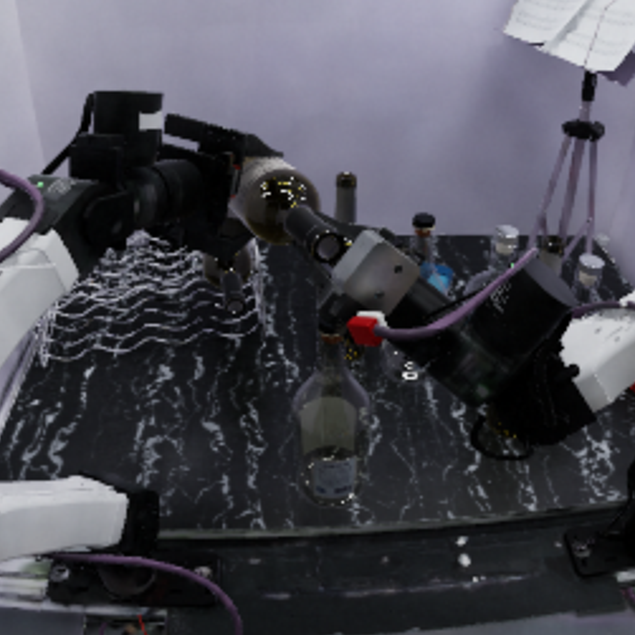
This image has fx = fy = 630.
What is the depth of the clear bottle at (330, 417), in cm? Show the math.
Real size ~ 8.7 cm
Edges: (290, 417), (371, 417)
Size in pixels = 371 - 290 = 81 px
Depth = focal length * real size / size in pixels = 630 * 8.7 / 81 = 67.7 cm
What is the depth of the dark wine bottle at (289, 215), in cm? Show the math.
Real size ~ 7.0 cm
Edges: (278, 245), (305, 175)
Size in pixels = sqrt((305 - 278)**2 + (245 - 175)**2) = 75 px
Depth = focal length * real size / size in pixels = 630 * 7.0 / 75 = 58.8 cm
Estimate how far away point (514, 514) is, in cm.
74.5
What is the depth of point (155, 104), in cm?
46.5
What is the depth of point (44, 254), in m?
0.388
